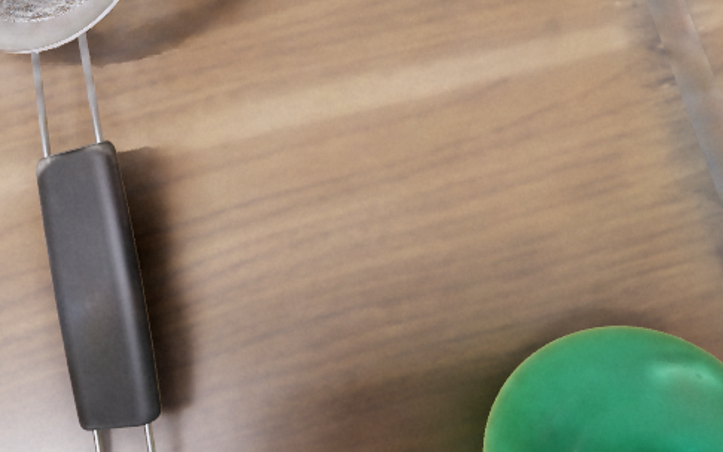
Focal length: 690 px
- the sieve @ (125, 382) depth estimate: 8.2 in
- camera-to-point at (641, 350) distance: 6.5 in
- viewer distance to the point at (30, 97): 9.6 in
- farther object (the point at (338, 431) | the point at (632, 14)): The point at (632, 14)
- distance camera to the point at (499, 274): 9.3 in
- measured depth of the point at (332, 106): 9.8 in
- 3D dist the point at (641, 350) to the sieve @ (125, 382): 5.8 in
